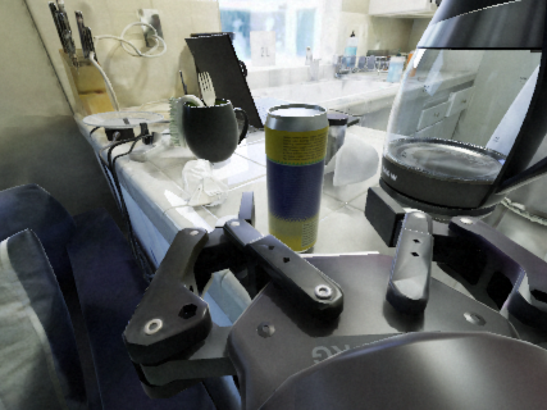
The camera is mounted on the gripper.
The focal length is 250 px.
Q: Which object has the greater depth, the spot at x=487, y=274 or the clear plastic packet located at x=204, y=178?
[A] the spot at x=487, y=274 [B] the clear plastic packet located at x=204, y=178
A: B
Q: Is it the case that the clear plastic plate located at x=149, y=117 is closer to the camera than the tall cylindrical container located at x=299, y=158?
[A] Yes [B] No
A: B
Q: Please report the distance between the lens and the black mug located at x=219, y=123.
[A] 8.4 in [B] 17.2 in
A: B
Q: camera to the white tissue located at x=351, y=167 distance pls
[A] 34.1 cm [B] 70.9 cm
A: A
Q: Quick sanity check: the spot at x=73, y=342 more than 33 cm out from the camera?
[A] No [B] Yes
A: B
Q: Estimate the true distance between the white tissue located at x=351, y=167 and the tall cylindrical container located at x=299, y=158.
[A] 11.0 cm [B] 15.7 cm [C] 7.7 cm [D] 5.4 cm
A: B
